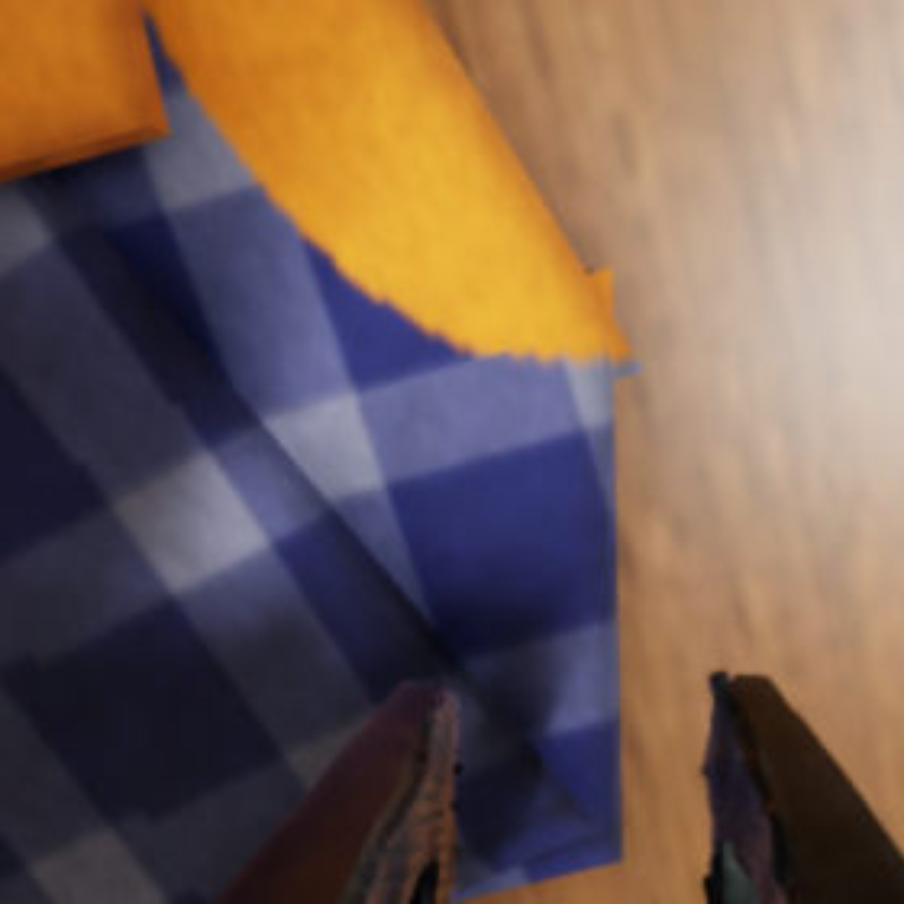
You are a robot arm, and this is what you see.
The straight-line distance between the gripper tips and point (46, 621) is 73 mm.
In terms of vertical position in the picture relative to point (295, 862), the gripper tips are further up.
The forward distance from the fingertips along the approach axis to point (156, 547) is 30 mm.
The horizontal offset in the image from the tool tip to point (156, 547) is 52 mm left.
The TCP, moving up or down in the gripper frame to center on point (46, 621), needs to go 11 mm down.
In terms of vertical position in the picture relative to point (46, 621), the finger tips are further down.
